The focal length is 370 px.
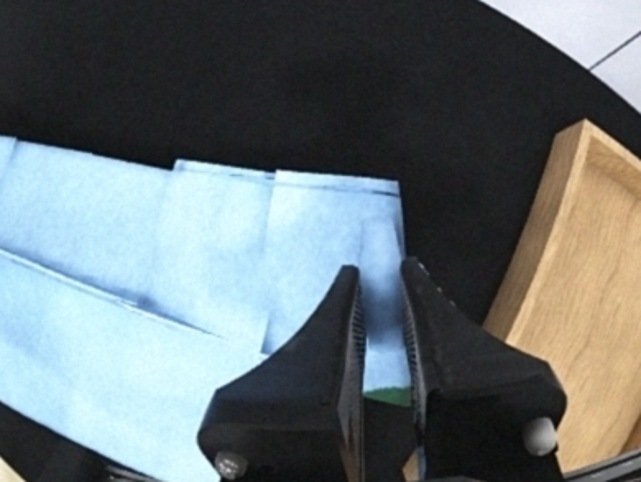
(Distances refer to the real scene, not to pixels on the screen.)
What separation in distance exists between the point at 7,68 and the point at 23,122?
0.08 m

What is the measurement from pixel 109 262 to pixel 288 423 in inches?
6.45

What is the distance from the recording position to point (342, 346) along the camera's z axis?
0.07 meters

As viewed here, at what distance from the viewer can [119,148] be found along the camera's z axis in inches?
9.59

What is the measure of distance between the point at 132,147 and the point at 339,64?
161 millimetres

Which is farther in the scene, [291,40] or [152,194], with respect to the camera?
[291,40]

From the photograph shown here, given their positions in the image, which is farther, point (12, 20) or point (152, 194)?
point (12, 20)

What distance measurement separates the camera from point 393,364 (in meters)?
0.12

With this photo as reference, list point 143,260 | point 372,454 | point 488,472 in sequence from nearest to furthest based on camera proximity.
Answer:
point 488,472, point 143,260, point 372,454

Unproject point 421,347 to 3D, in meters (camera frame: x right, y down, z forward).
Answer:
(0.019, 0.020, 0.066)

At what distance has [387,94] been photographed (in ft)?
0.78

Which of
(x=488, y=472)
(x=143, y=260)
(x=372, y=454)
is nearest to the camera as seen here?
(x=488, y=472)

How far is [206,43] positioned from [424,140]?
176 millimetres

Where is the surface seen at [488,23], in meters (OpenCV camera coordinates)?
(0.130, -0.169, 0.235)

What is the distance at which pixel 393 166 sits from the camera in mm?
236

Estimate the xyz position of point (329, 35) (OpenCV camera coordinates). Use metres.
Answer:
(0.004, -0.147, 0.239)

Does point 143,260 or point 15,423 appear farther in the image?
point 15,423

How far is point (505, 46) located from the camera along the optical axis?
0.768 ft

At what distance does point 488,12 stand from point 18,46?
17.35 inches

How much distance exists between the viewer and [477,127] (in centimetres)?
23.4

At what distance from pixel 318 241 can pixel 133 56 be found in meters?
0.23

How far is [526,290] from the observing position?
0.20 metres

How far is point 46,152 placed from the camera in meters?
0.19
